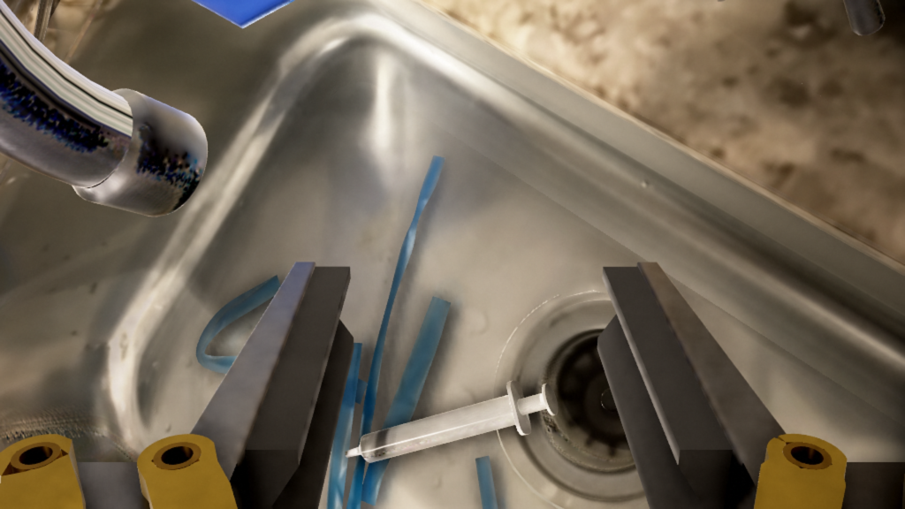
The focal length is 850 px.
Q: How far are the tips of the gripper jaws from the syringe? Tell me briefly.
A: Looks like 24.4 cm.
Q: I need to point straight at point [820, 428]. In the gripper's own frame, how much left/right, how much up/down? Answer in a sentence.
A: Aligning the claw with point [820, 428] in the gripper frame takes 15.4 cm right and 12.7 cm down.
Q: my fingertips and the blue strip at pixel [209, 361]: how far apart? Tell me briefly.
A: 36.4 cm, roughly.
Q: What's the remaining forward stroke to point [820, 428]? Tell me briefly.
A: Estimated 13.9 cm.
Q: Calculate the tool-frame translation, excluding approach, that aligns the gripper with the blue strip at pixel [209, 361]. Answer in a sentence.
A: The gripper should go 15.3 cm left and 17.4 cm down.
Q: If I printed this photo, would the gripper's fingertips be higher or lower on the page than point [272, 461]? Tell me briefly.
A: The gripper's fingertips are higher in the photo.
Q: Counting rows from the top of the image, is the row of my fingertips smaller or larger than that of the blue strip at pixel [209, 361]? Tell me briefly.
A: The row number is smaller for the fingertips.
